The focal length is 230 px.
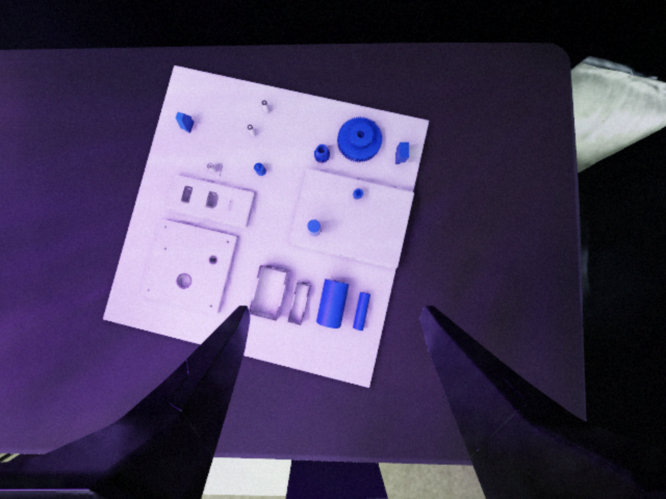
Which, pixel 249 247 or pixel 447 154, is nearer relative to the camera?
pixel 249 247

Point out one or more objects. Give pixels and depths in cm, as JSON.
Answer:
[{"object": "thin blue rod", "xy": [361, 312], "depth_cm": 31.3}, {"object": "large blue cylinder", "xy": [335, 306], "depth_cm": 29.4}]

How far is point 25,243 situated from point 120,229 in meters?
0.143

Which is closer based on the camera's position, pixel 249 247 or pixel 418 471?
pixel 249 247

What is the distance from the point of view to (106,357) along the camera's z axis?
0.310m

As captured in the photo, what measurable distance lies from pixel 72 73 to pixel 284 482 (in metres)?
1.250

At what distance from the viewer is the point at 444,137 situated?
13.94 inches

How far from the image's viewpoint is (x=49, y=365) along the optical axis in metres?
0.305

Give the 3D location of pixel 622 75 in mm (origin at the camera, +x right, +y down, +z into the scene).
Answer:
(859, -523, 773)

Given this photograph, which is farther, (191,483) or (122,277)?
(122,277)

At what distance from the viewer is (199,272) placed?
1.015 ft

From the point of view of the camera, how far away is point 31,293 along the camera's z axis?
12.15 inches

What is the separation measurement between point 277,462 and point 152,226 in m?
0.969

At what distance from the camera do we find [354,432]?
1.065 feet

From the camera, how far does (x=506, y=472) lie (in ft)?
0.251

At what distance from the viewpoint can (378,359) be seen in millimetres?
332

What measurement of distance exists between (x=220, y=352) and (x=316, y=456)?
34.1 cm

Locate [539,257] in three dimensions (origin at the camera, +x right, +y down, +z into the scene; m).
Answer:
(0.285, 0.011, 0.352)
